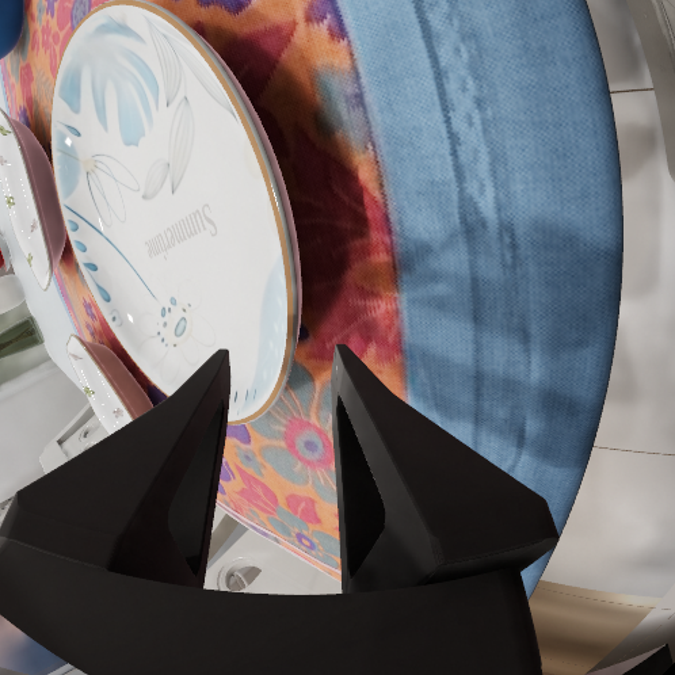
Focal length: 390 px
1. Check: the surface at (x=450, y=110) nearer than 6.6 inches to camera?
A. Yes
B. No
A
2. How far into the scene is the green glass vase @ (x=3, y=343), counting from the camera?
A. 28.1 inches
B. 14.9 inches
A
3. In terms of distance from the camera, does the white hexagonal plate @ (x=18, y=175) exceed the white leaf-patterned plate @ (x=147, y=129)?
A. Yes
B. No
A
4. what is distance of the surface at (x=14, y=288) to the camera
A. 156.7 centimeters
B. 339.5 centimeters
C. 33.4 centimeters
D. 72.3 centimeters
D
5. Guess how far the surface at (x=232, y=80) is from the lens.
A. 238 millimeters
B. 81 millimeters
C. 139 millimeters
B
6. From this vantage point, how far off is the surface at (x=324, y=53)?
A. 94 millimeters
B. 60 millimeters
A
